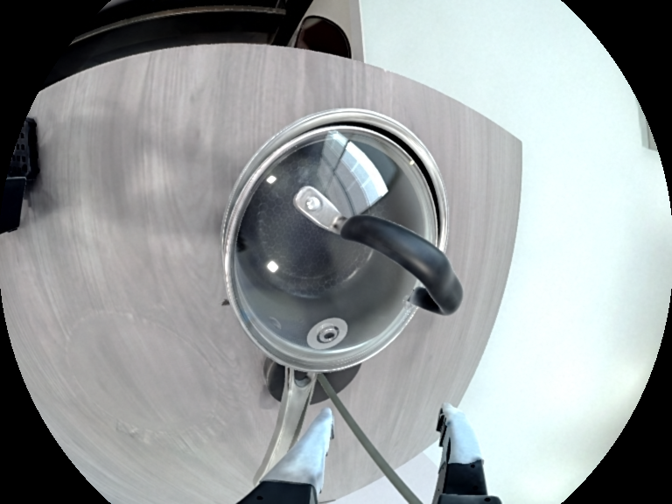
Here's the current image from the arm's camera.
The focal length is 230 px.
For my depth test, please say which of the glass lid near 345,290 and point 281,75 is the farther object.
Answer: Point 281,75 lies farther out.
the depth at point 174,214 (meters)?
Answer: The depth is 0.146 meters.
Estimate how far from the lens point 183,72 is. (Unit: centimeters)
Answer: Depth: 11.4 centimeters.
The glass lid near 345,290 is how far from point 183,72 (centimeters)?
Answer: Roughly 19.9 centimeters.
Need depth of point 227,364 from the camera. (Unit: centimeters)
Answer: Its depth is about 19.9 centimeters.
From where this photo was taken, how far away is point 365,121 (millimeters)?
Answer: Roughly 113 millimeters from the viewpoint.
